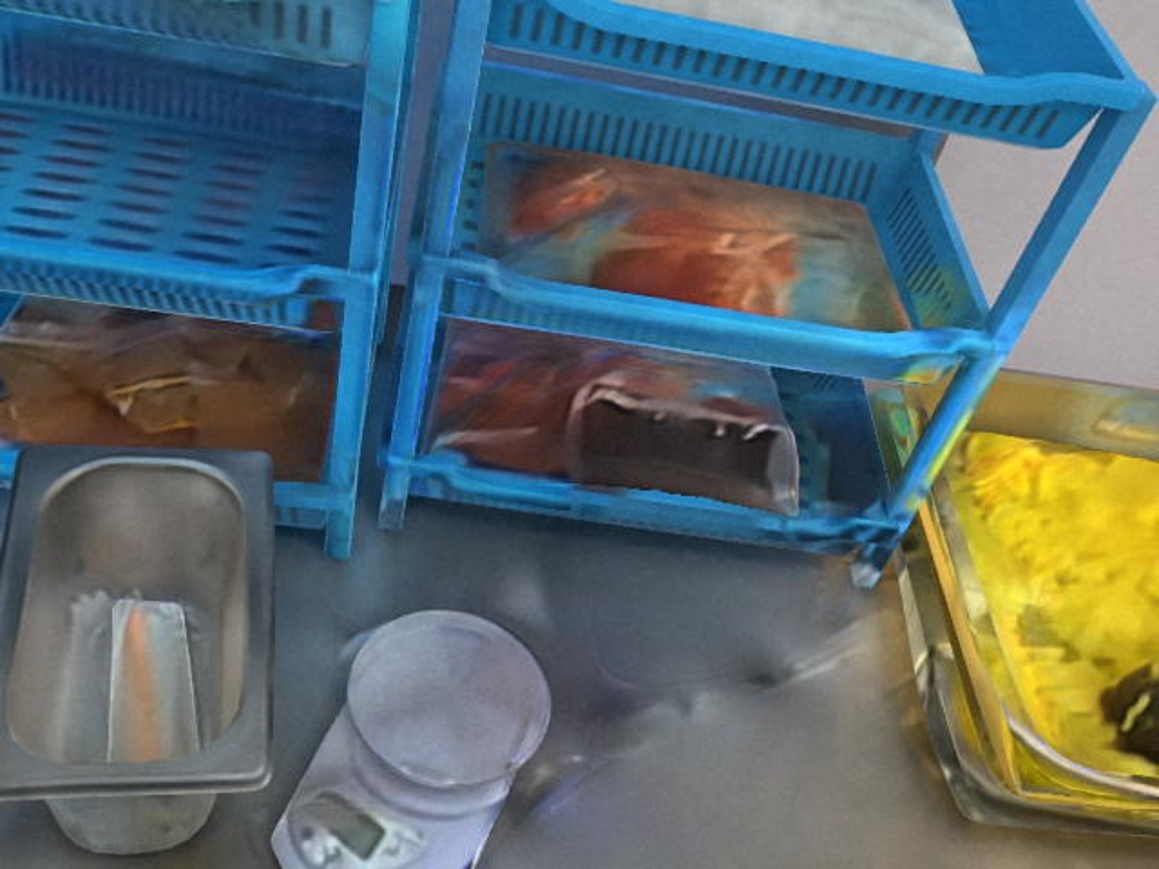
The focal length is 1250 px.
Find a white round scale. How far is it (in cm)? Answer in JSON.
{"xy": [388, 755], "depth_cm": 55.7}
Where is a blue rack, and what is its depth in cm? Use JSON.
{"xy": [1027, 105], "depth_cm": 53.2}
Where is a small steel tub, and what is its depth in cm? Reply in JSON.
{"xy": [120, 560], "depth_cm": 59.8}
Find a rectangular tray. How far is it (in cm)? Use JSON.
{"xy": [1111, 784], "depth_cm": 57.8}
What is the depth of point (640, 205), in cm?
69.3
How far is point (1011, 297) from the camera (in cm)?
59.7
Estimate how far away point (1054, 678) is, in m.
0.672
